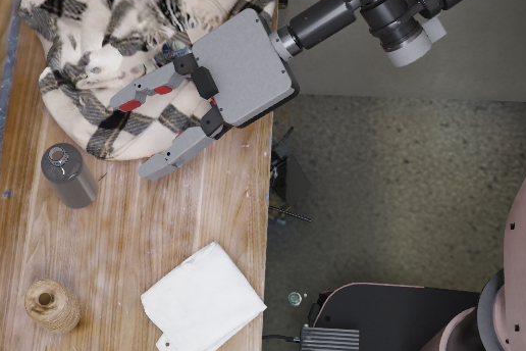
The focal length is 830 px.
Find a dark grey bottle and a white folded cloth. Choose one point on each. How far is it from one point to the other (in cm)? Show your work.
Dark grey bottle: at (77, 188), depth ~ 131.2 cm
White folded cloth: at (206, 304), depth ~ 129.3 cm
Difference in the image plane ~ 27.0 cm
Depth difference = 131.2 - 129.3 = 1.9 cm
Distance = sqrt(difference in the image plane**2 + depth difference**2) = sqrt(27.0**2 + 1.9**2) = 27.1 cm
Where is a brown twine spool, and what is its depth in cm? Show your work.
Position in the image: (59, 303)
Edges: (36, 322), (69, 289)
Size in pixels = sqrt((69 - 36)**2 + (322 - 289)**2) = 47 px
Actual size ~ 6.7 cm
Distance from the camera = focal length * actual size / size in pixels = 830 * 6.7 / 47 = 118.3 cm
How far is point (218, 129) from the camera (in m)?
1.221
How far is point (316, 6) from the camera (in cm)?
116.0
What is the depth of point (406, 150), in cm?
227.5
